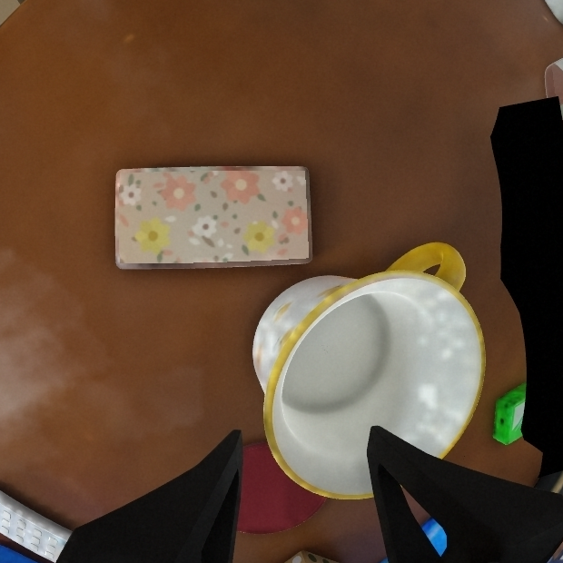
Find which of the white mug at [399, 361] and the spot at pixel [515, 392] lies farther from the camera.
The spot at pixel [515, 392], I'd say.
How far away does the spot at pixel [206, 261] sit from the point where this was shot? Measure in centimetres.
Around 17.3 centimetres.
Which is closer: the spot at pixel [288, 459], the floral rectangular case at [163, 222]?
That would be the spot at pixel [288, 459].
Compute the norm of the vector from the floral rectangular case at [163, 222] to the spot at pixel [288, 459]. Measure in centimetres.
Close to 12.7 centimetres.
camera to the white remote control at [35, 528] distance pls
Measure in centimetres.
The camera is 16.3 centimetres from the white remote control at [35, 528].
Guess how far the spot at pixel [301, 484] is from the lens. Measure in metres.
About 0.120 metres from the camera.
